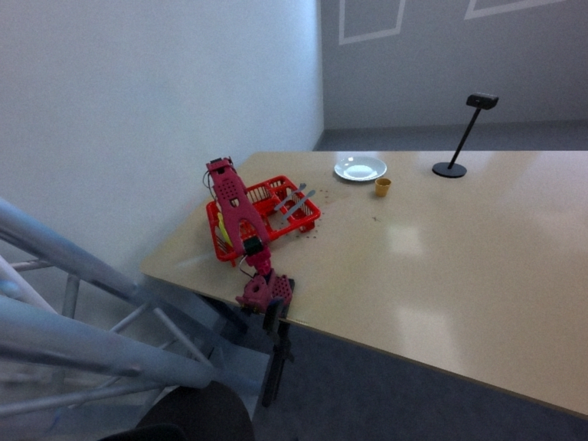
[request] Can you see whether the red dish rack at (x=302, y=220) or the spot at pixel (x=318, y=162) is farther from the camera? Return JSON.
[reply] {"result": "spot at pixel (x=318, y=162)"}
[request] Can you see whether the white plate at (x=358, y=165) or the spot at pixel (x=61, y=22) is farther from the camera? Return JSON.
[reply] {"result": "white plate at (x=358, y=165)"}
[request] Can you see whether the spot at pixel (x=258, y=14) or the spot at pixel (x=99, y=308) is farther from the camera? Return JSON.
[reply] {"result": "spot at pixel (x=258, y=14)"}
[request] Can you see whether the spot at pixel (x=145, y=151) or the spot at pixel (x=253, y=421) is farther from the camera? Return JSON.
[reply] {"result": "spot at pixel (x=253, y=421)"}
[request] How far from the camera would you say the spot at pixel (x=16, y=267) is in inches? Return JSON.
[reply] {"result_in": 12.9}
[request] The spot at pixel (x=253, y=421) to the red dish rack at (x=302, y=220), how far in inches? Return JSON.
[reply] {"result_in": 37.5}
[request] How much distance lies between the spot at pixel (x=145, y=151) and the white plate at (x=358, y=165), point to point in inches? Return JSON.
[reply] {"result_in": 31.0}
